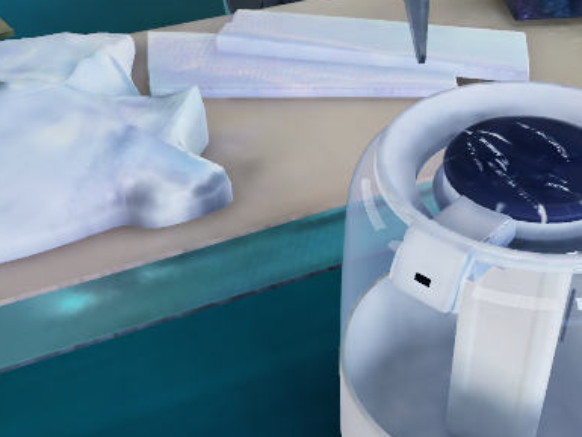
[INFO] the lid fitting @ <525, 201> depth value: 32 centimeters.
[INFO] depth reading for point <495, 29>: 88 centimeters.
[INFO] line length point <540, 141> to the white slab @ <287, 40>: 50 centimeters.
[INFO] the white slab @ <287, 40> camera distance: 82 centimeters.
